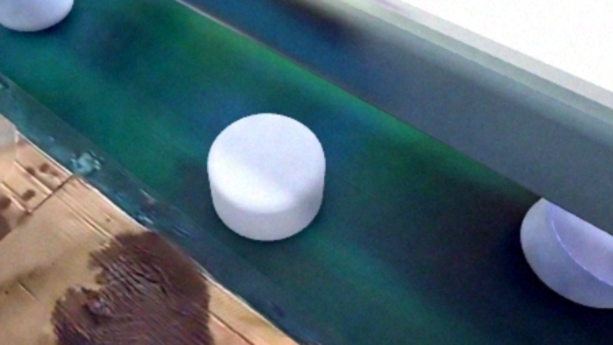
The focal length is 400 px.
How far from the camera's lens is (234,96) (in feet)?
2.205

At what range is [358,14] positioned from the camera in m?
0.124

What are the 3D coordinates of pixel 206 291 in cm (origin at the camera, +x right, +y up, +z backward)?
(-12.5, -14.7, -48.5)

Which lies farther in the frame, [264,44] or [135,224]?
[135,224]

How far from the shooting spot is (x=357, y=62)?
0.134 meters

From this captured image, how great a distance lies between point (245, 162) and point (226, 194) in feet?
0.158

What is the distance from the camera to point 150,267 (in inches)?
19.48

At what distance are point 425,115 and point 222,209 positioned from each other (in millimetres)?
414

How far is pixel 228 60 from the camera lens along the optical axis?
28.15 inches

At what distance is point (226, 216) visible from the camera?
0.519 meters

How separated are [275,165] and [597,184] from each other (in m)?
0.404

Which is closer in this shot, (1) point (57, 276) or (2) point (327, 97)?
(1) point (57, 276)

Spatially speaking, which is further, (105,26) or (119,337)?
(105,26)

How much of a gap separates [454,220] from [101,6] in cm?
75.1

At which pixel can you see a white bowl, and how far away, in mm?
[289,171], 499 mm

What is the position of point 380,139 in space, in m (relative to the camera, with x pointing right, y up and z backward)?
(0.114, 0.050, -0.642)

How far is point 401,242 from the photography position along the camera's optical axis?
0.552 metres

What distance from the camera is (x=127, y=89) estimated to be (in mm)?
666
